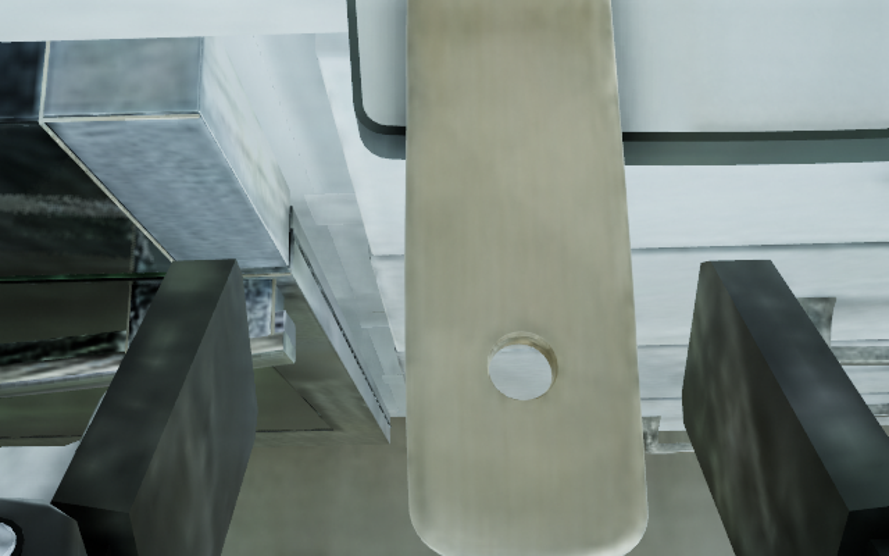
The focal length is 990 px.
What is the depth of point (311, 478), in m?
1.051
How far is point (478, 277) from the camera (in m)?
0.115
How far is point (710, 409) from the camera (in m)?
0.099
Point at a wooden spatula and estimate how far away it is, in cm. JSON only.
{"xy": [543, 250], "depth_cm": 11.5}
